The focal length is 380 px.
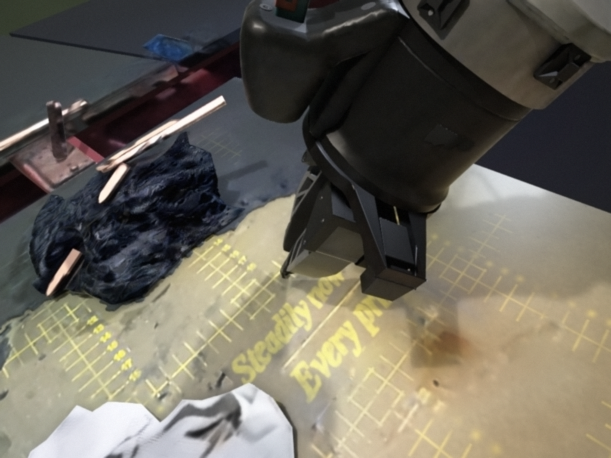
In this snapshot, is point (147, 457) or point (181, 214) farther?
point (181, 214)

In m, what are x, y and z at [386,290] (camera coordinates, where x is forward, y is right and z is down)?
(0.150, 0.032, 0.024)

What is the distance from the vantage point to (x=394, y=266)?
15.2 centimetres

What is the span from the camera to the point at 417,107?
0.449 ft

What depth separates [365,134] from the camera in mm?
152

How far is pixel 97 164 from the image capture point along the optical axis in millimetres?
390

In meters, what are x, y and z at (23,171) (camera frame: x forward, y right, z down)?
(0.410, -0.304, -0.062)

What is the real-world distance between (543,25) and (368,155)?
0.07m

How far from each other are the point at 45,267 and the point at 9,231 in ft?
0.31

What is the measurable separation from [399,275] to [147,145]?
0.23 meters

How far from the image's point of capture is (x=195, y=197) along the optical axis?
287 millimetres

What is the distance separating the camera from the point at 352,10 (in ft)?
0.45

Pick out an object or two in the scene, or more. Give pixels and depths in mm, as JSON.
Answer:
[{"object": "long wooden stick", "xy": [146, 144], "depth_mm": 294}]

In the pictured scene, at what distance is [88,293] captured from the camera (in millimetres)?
271

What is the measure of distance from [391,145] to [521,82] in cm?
4.7

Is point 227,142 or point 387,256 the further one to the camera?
point 227,142

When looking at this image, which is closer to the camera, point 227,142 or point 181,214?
point 181,214

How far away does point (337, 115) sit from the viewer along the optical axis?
159 mm
